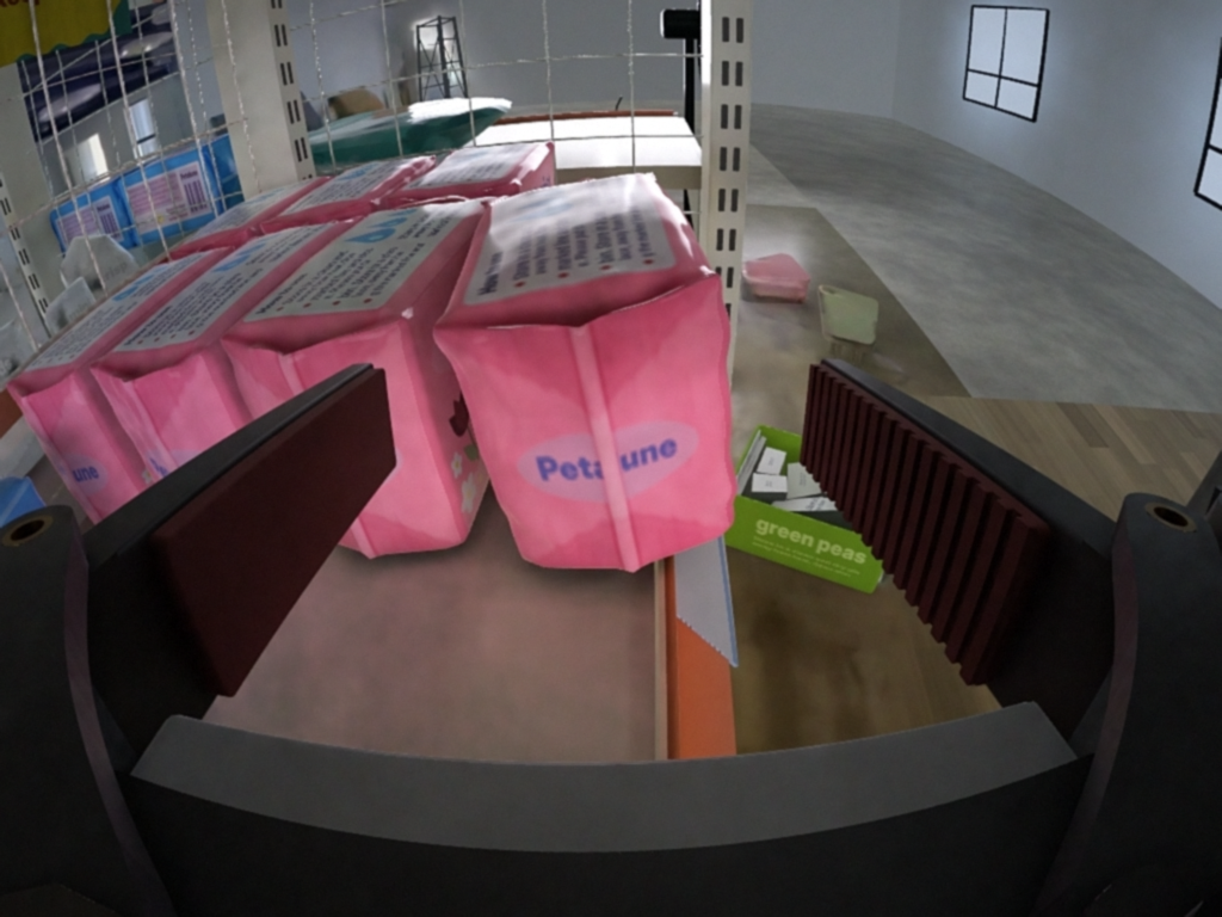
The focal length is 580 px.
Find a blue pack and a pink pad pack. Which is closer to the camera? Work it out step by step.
Blue pack: at (112, 220), depth ≈ 41.5 cm
Pink pad pack: at (563, 332), depth ≈ 13.6 cm
Comparison: 13.6 < 41.5
Answer: pink pad pack
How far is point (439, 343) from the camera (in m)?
0.144
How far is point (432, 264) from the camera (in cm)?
18.5
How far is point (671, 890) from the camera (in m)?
0.018
